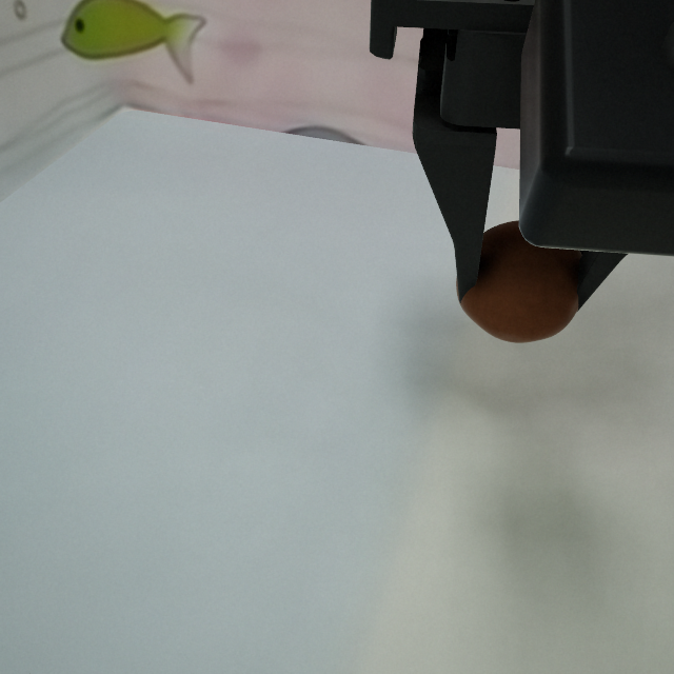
Prompt: Does the spot at pixel (638, 206) lie beyond 20 cm of the camera?
[A] Yes
[B] No
Response: B

Prompt: The spot at pixel (585, 2) further away than the spot at pixel (479, 191)?
[A] No
[B] Yes
Response: A

Prompt: How far is the spot at pixel (534, 143) from where the picture was taken?
[A] 5 cm
[B] 11 cm
[C] 3 cm
[D] 1 cm
Response: B

Prompt: Distance between the spot at pixel (534, 143) and the spot at pixel (471, 58) please
[A] 11 cm
[B] 4 cm
[C] 7 cm
Response: C

Prompt: Which is the closer of the two, the spot at pixel (471, 58) or the spot at pixel (601, 105)?
[A] the spot at pixel (601, 105)
[B] the spot at pixel (471, 58)
Response: A

Prompt: is the camera less than 30 cm away from the spot at pixel (635, 250)
[A] Yes
[B] No
Response: A

Prompt: Find the distance between the spot at pixel (638, 206) and the spot at pixel (585, 2).
[A] 5 cm
[B] 2 cm
[C] 3 cm
Response: C

